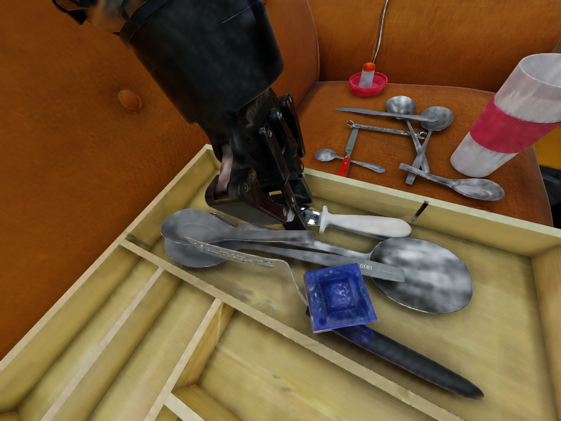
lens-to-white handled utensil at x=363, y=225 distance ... 7.9 inches
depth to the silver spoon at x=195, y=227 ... 8.8 inches
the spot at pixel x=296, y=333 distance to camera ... 5.5 inches
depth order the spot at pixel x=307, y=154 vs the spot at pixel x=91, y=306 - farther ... The spot at pixel x=307, y=154
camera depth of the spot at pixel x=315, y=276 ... 5.8 inches
